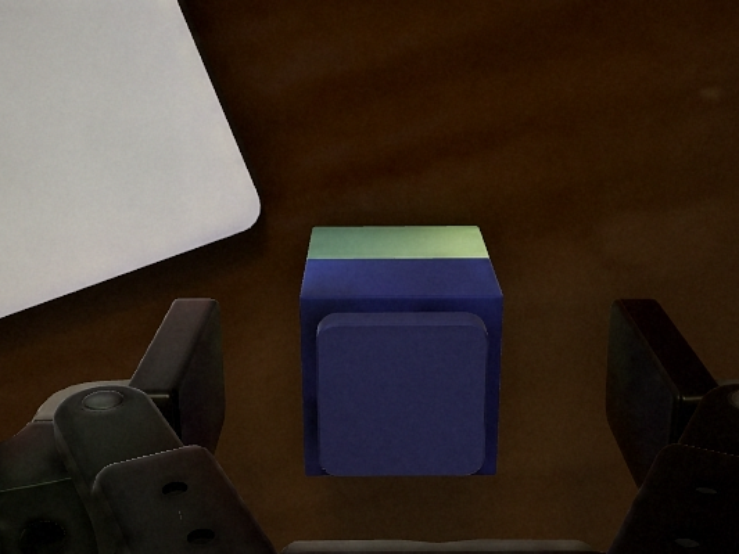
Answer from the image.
The distance between the camera and the point at <142, 324> comes out to 20.5 centimeters.
The point at <555, 281> is at a depth of 20.2 centimeters.
The distance from the camera to the point at <578, 301> is 20.3 centimeters.
In this image, the depth of the point at <266, 169> is roughly 19.4 centimeters.
The estimated depth of the point at <401, 434> from the camera is 16.3 centimeters.
Looking through the camera, the point at <476, 72> is about 18.8 centimeters away.
Measured point to point, the point at <142, 324> and the point at <476, 72> are 8.1 centimeters apart.
The distance separating the point at <401, 434> and the point at <266, 169> is roughly 6.0 centimeters.
